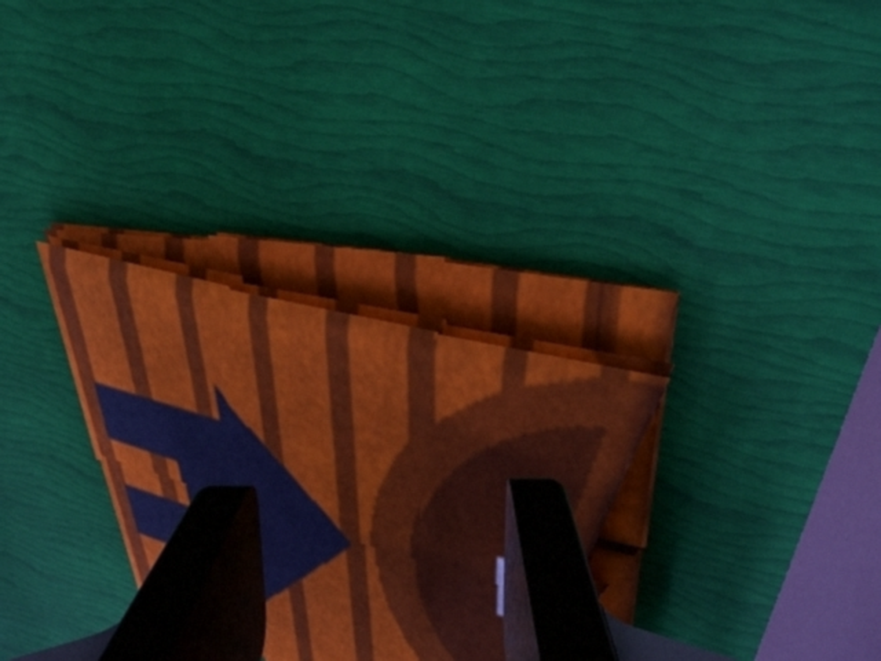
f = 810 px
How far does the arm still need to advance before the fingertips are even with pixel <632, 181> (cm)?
12.1 centimetres
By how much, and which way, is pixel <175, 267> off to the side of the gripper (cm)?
left 7.6 centimetres
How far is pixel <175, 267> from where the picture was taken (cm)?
25.4 centimetres
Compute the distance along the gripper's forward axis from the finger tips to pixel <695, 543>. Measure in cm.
13.6 centimetres
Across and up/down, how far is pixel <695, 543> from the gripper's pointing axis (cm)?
right 8.5 centimetres, down 8.3 centimetres
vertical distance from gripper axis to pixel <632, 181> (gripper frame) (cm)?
up 2.9 centimetres
